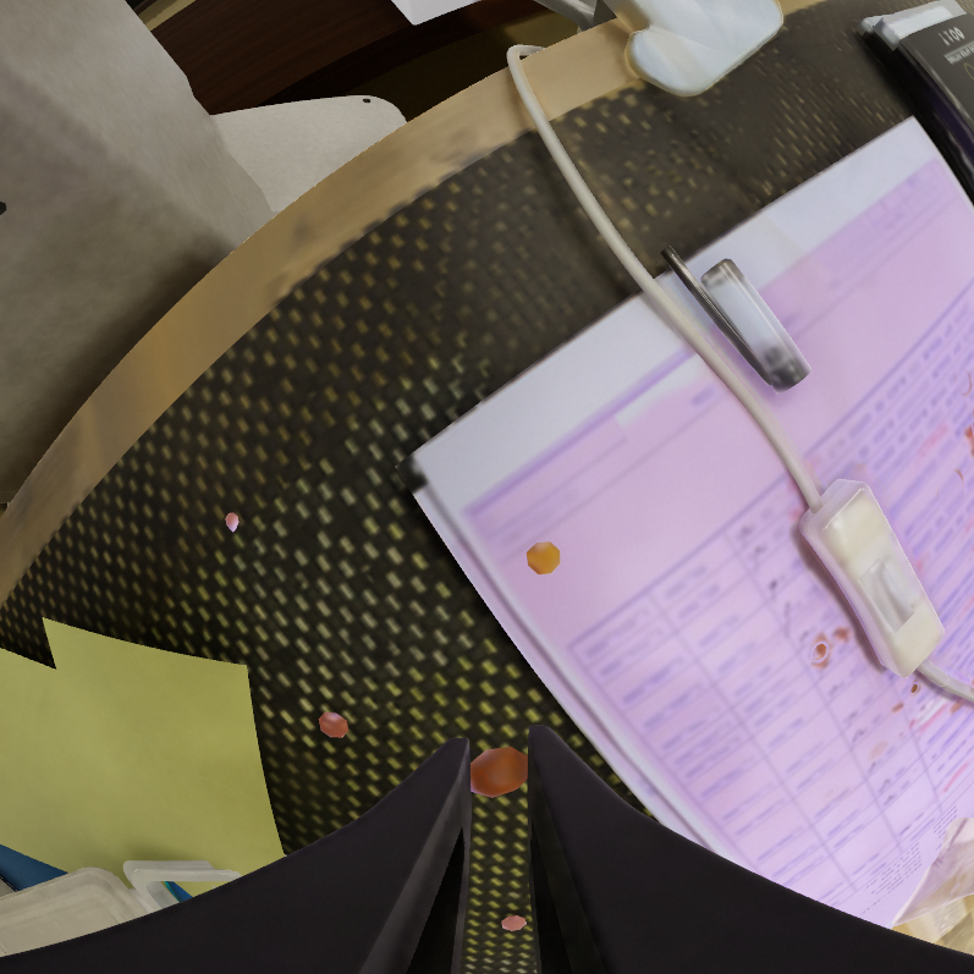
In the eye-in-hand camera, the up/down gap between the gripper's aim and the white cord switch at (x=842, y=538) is 2.4 centimeters up.
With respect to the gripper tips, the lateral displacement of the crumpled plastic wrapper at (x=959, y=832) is 19.0 centimeters to the right.
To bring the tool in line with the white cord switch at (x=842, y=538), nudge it right.
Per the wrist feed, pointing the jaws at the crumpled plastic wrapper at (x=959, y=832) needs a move down.
